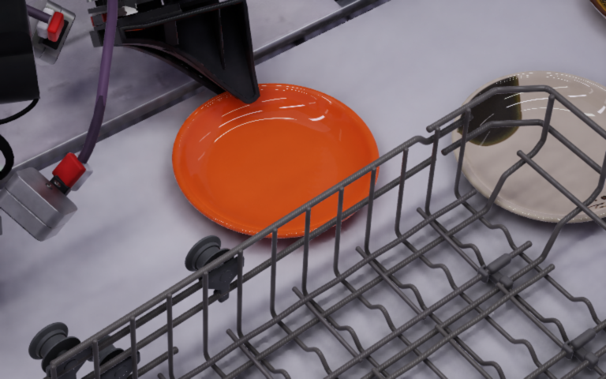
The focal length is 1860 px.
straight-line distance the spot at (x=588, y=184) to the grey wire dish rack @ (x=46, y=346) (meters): 0.45
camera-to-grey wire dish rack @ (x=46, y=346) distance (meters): 1.15
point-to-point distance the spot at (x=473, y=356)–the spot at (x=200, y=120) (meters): 0.28
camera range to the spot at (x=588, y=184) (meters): 1.38
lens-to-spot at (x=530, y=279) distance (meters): 1.30
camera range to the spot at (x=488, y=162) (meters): 1.39
